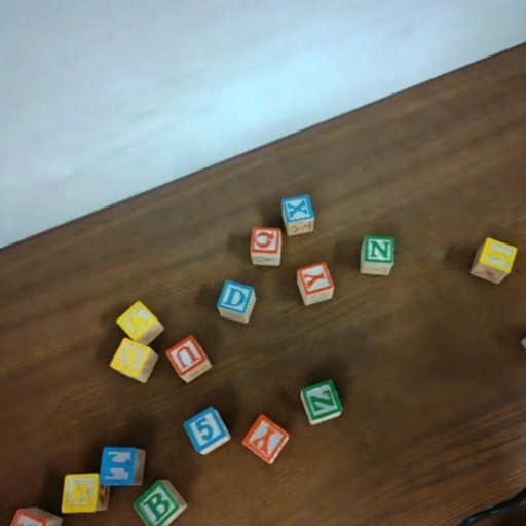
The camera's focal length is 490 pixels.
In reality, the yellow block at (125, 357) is 0.040 meters wide.
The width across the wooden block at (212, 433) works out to 0.032 meters.
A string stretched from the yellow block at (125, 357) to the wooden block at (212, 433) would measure 0.112 meters.
